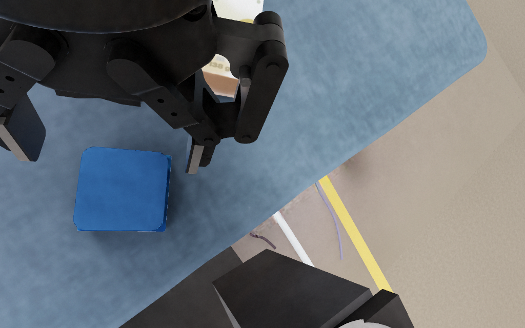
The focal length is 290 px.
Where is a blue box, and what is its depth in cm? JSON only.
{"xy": [106, 175], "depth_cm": 21.2}
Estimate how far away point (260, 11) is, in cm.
28.7
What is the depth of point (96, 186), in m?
0.209
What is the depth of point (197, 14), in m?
0.092
